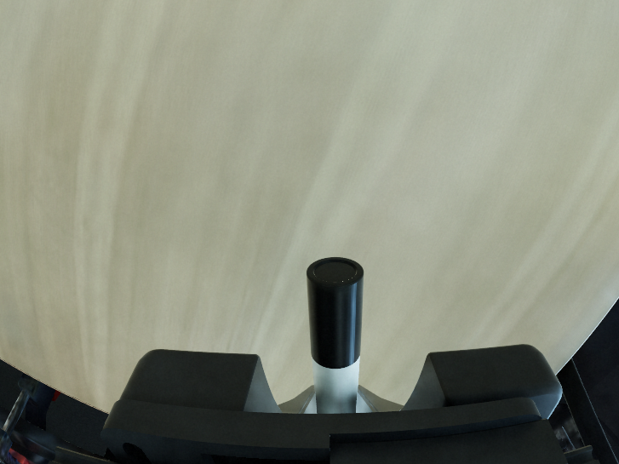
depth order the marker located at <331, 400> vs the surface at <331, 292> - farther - The marker located at <331, 400>
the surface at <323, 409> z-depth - 13.2 centimeters
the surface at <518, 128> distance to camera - 16.2 centimeters
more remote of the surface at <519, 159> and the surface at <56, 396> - The surface at <56, 396>
